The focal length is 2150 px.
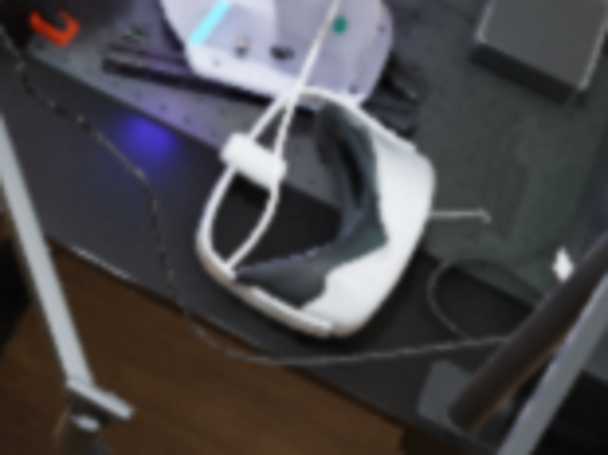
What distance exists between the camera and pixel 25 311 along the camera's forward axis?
259.3cm

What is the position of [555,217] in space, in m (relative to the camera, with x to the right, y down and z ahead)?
(0.234, -0.010, 2.053)

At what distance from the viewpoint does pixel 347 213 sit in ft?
6.455

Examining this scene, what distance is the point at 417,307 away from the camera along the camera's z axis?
1.977 metres

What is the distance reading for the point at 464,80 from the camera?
209.7 centimetres

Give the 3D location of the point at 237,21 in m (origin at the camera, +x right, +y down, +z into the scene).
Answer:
(-0.060, -0.185, 1.933)

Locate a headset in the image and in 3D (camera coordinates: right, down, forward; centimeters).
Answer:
[362,162], at (5.1, -5.7, 191.0)

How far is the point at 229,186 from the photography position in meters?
1.976

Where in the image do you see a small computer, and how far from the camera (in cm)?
(551, 25), 211.0 cm

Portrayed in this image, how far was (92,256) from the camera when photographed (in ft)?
6.230

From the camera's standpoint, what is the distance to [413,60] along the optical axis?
208.4cm

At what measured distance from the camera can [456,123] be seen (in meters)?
2.070
